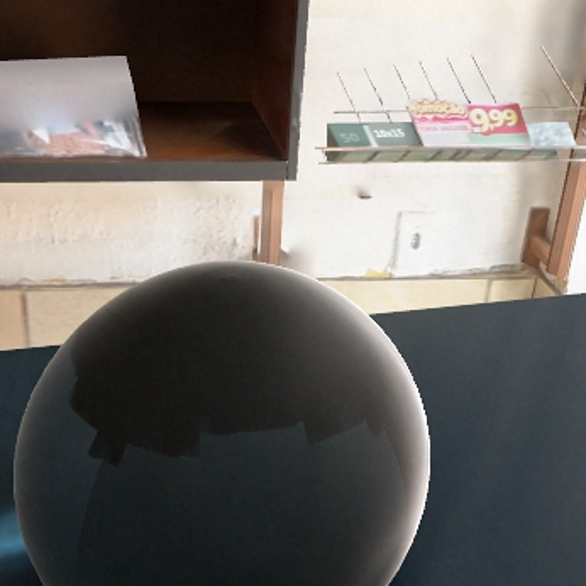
Prompt: Measure the straight-line distance from pixel (176,51) to pixel (329,420). Use inches. Tell me briefly.
Response: That's roughly 56.0 inches.

Prompt: Work out which of pixel (92,554) and pixel (176,51) is closer to the camera. Tell me briefly.
Response: That's pixel (92,554).

Prompt: closer one? pixel (486,393) / pixel (329,420)
Tell me briefly.
Response: Closer: pixel (329,420)

Prompt: Pixel (5,524) nearer to the lens than pixel (212,56)? (yes/no)
Response: yes

Prompt: Determine the distance from pixel (486,393) to pixel (212,56). Use inches. Tell me briefly.
Response: Straight line: 52.5 inches.

Prompt: Calculate the distance from pixel (92,554) to pixel (434,492). Use inches. Tell me briefly.
Response: About 4.0 inches, straight-line.

Prompt: Can you tell if pixel (434,492) is more than 4 inches away from the camera? (yes/no)
Response: yes

